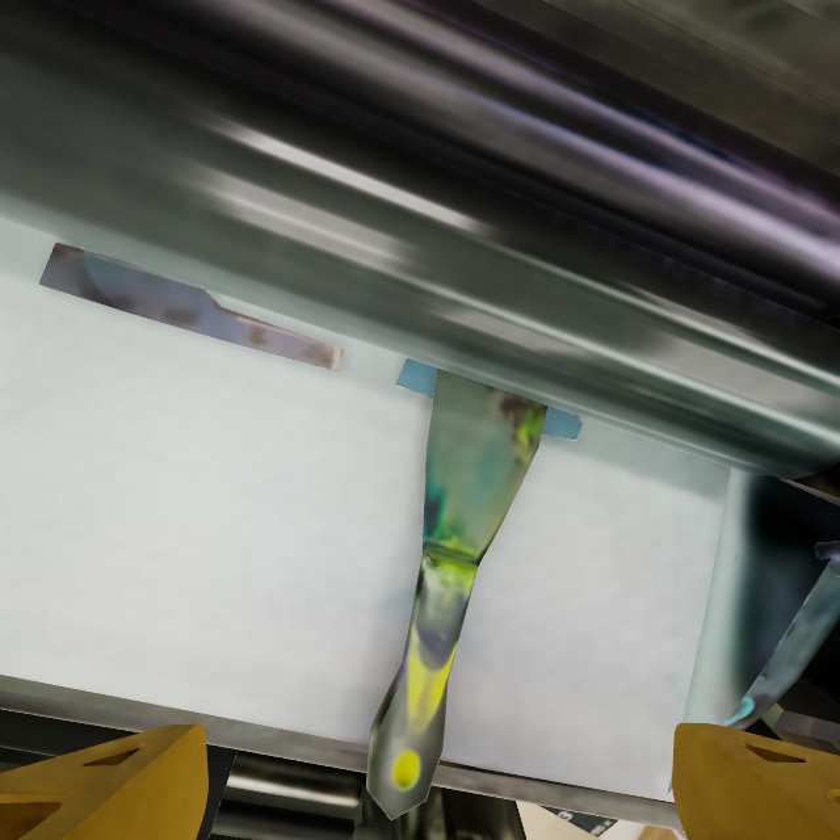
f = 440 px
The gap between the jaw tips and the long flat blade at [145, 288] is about 22.5 cm.
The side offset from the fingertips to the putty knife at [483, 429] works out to 3.0 cm right.
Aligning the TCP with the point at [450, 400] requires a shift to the right.
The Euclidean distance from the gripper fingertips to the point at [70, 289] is 23.9 cm.
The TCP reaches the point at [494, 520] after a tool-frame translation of 3.4 cm right, 1.8 cm down and 15.3 cm forward.
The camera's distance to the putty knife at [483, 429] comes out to 22.9 cm.
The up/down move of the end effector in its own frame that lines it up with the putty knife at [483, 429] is 2.7 cm up.
